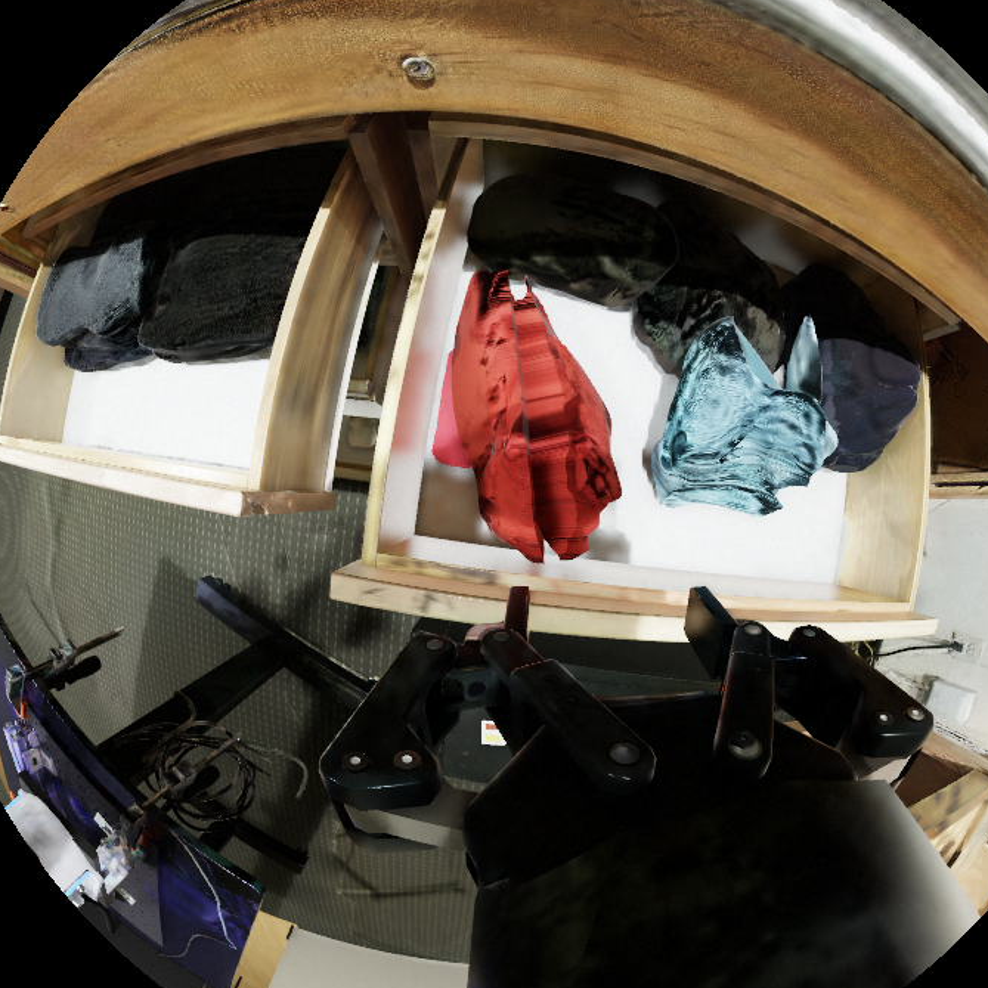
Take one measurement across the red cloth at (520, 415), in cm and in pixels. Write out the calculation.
Actual span ≈ 14.7 cm
Edge pixels: (457, 433), (599, 394)
Span in pixels = √((599 − 457)² + (433 − 394)²) = 147 px
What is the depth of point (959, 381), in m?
0.73
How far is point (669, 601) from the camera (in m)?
0.32
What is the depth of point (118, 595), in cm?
90.2
